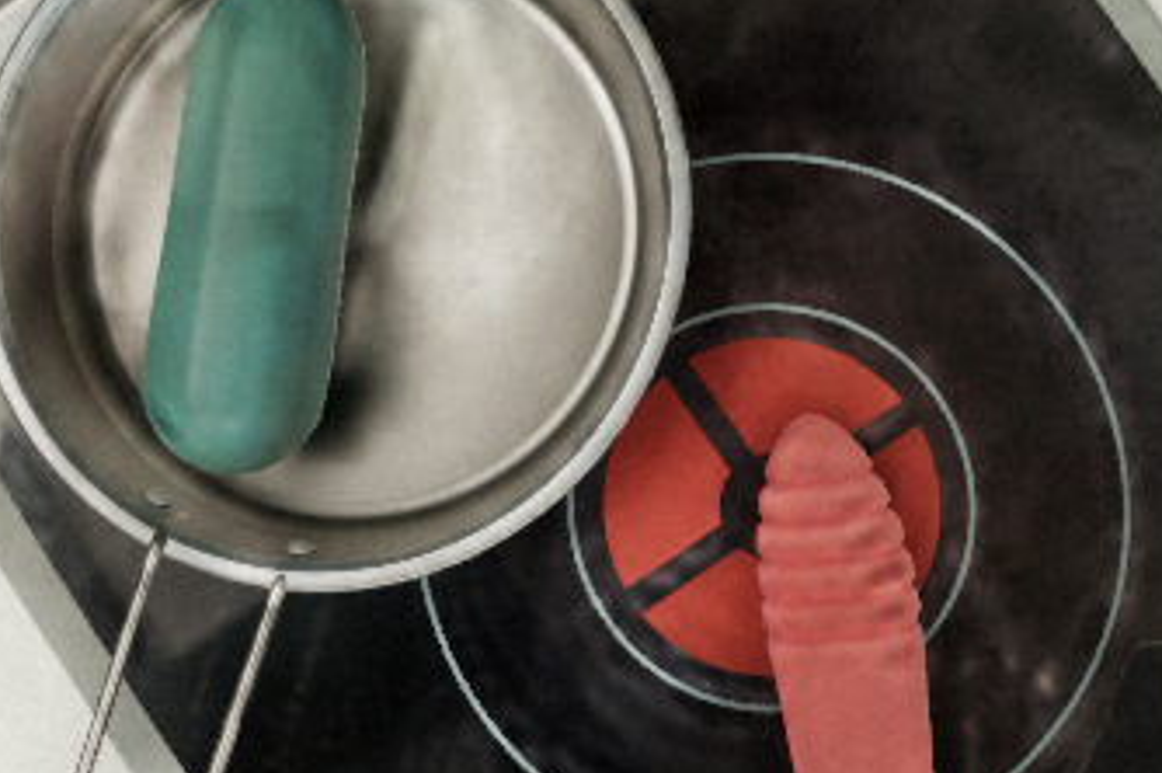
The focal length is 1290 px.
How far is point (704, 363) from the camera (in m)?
0.197
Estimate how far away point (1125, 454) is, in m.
0.195
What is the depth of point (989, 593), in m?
0.194
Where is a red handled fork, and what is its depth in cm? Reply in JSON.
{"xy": [833, 531], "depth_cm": 18.2}
